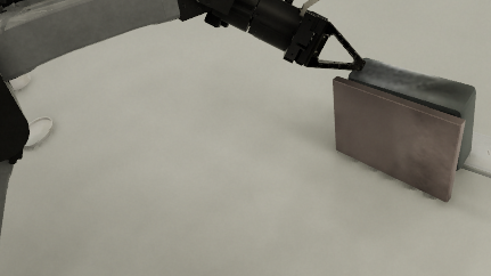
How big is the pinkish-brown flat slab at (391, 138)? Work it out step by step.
Real span ≈ 17.5 cm
Endpoints: (335, 119), (457, 161)
Span in pixels = √((457 − 335)² + (161 − 119)²) = 129 px
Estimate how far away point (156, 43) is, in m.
1.006
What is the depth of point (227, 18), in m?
0.514
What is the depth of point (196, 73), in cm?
88.0
